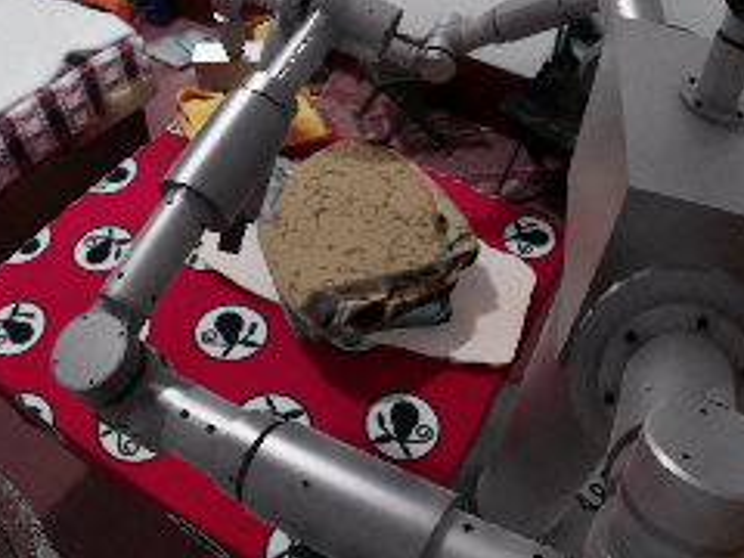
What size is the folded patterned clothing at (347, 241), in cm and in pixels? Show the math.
Real size ≈ 31.2 cm
Edges: (273, 278), (446, 192)
Size in pixels = √((446 − 273)² + (278 − 192)²) = 193 px
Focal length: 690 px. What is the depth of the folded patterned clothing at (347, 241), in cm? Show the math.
Depth = focal length × real size / size in pixels = 690 × 31.2 / 193 = 111.5 cm
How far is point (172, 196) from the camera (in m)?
0.46
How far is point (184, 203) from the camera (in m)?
0.46
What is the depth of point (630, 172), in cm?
45.6
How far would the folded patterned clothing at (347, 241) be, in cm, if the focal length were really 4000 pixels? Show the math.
Depth = focal length × real size / size in pixels = 4000 × 31.2 / 193 = 646.6 cm
